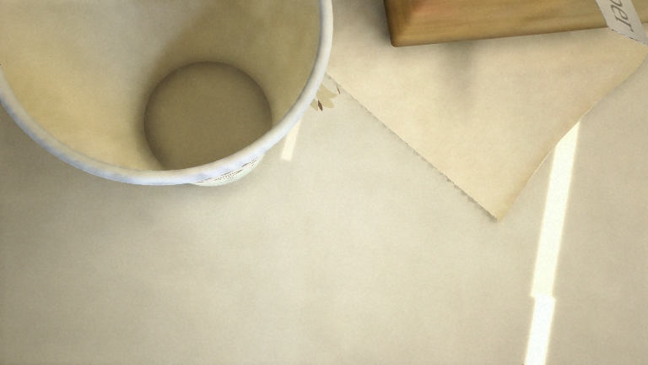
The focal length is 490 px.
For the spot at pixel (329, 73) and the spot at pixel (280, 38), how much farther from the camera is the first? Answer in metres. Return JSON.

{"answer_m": 0.067}

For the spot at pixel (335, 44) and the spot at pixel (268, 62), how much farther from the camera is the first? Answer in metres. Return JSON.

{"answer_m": 0.044}

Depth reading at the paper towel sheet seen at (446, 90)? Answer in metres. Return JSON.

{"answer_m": 0.253}

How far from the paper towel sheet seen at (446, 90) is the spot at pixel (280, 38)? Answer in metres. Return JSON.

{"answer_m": 0.108}

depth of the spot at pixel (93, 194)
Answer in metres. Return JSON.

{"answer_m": 0.227}

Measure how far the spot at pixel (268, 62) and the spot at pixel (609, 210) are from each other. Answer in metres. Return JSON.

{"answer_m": 0.190}

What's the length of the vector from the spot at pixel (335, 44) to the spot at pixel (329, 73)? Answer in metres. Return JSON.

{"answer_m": 0.016}

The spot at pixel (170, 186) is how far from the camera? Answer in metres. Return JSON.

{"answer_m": 0.231}

